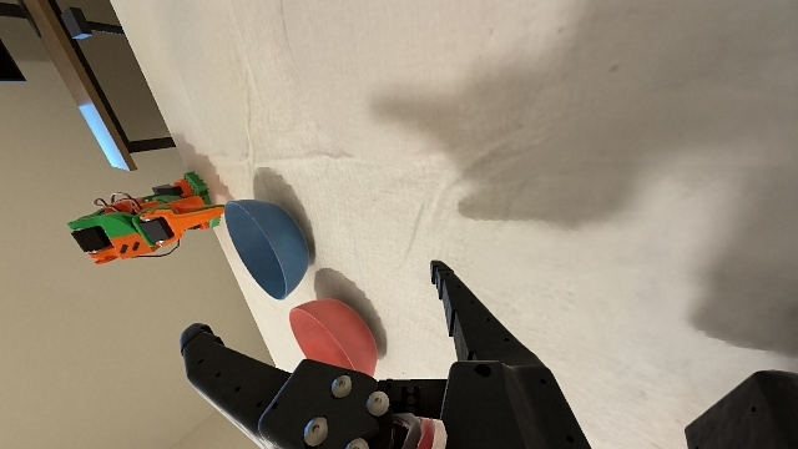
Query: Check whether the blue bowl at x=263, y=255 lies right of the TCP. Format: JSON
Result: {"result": false}
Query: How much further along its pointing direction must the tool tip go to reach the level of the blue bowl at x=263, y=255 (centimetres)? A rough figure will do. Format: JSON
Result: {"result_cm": 17}
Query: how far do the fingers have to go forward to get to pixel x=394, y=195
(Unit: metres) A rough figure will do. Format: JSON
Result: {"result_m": 0.06}
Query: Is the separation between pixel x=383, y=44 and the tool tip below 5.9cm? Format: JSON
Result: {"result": false}
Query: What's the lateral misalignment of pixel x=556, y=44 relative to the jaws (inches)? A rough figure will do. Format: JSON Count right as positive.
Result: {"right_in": 2}
